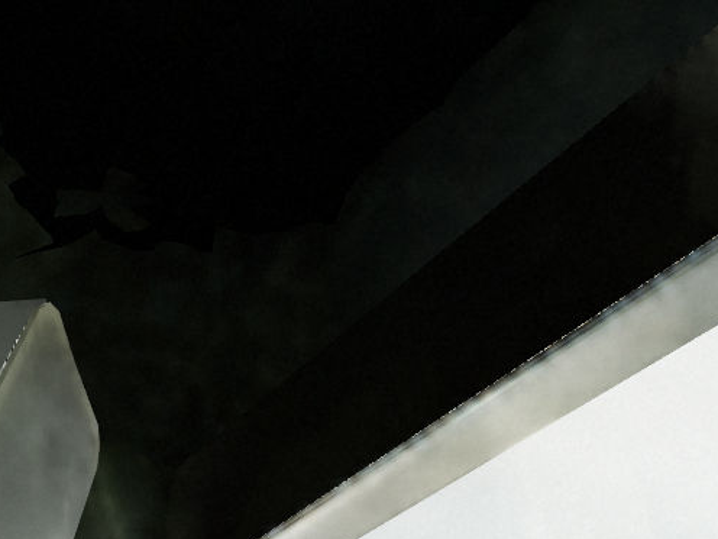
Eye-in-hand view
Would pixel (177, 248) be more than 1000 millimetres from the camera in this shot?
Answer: No.
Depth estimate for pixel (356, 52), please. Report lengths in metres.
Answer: 0.44 metres.
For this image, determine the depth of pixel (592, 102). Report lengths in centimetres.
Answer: 34 centimetres.
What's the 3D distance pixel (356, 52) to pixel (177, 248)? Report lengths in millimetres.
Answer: 165 millimetres.
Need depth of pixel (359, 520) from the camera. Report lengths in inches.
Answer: 8 inches.
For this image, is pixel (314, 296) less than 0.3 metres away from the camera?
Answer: No.
